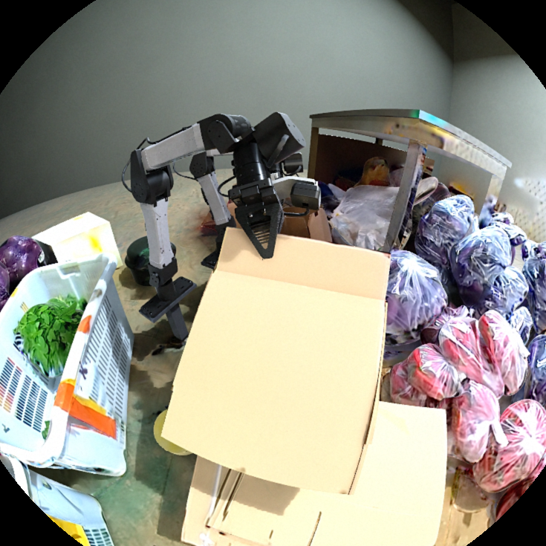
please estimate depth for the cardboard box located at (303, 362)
About 10 inches from the camera.
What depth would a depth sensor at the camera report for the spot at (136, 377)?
The depth is 26 inches.
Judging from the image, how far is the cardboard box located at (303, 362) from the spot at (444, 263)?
Approximately 34 inches.
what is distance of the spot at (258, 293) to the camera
It's 12 inches away.
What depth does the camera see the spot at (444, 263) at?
I'd estimate 30 inches.
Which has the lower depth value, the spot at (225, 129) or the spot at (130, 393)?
The spot at (225, 129) is closer.
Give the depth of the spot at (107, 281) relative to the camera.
I'd say 21 inches.
